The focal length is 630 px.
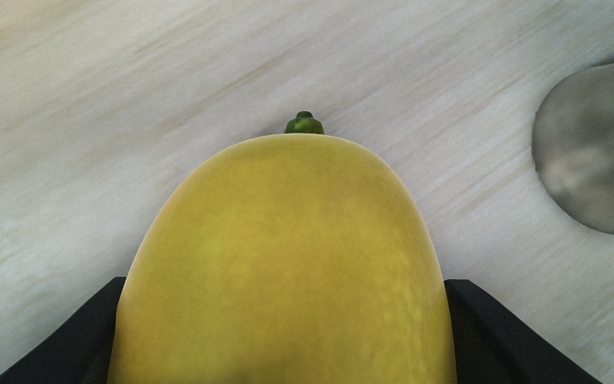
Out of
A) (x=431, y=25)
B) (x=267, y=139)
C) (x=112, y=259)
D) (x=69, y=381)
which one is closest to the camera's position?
(x=69, y=381)

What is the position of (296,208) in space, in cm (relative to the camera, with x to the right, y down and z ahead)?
(-0.2, 0.2, 9.4)

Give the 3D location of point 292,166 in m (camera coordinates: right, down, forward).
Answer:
(-0.002, -0.004, 0.099)

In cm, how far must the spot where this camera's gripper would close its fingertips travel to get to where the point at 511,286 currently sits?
6.6

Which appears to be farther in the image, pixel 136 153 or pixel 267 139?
pixel 136 153

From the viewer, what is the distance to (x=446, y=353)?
4.13 inches

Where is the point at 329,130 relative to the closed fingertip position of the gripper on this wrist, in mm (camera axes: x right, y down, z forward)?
(9, -40, 38)

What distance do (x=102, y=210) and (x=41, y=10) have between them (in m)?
0.05

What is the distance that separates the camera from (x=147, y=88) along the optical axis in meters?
0.16

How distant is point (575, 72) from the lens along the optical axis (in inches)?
6.91

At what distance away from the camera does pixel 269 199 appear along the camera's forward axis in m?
0.09

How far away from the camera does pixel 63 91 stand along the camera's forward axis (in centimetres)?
15.8

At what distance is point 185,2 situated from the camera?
166 millimetres

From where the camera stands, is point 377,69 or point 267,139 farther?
point 377,69

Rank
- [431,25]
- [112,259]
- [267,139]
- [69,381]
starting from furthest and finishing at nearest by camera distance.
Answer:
[431,25]
[112,259]
[267,139]
[69,381]

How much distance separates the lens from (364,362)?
0.292 ft

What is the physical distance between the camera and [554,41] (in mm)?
176

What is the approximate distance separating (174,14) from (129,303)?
0.307 feet

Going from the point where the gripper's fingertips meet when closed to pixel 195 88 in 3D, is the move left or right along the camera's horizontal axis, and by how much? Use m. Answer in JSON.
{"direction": "left", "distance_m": 0.025}

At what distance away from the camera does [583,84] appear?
0.525 ft

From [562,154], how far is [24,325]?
0.448 ft

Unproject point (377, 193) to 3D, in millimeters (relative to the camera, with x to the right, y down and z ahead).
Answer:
(11, 0, 102)

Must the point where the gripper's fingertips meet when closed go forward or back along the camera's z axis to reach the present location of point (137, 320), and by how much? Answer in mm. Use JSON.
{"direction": "back", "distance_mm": 33}

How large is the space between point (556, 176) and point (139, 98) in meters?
0.11

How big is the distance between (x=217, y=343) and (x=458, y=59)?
11.6 cm

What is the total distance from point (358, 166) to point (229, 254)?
0.088 ft

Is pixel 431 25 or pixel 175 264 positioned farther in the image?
pixel 431 25
